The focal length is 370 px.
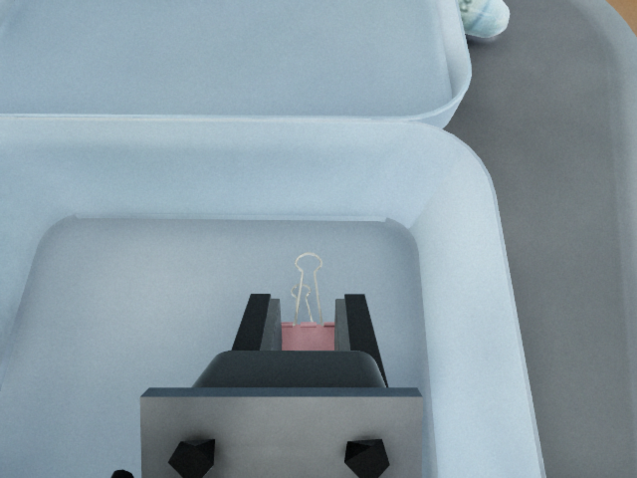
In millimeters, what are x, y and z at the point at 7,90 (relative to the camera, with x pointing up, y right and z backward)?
(67, -141, -169)

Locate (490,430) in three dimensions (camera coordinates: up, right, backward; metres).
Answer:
(-0.063, 0.056, -0.123)

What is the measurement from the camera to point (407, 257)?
20.4cm

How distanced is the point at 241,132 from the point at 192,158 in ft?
0.099

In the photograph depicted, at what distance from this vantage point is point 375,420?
3.6 centimetres

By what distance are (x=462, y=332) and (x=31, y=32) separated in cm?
24.5

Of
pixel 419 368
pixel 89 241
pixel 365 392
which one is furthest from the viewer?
pixel 89 241

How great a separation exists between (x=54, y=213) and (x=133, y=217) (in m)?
0.040

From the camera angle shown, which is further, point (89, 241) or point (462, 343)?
point (89, 241)

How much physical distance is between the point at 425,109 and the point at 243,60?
0.087 meters

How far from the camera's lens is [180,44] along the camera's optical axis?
0.594ft

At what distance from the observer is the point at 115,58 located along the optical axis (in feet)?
0.582

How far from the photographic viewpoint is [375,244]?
206mm

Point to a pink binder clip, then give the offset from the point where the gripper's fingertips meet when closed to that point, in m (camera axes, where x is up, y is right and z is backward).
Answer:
(316, 336), offset (-0.003, 0.003, -0.003)

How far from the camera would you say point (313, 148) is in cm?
15.3

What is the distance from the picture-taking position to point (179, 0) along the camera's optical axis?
195 millimetres

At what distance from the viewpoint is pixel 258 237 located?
0.208 metres

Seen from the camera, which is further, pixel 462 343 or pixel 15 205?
pixel 15 205
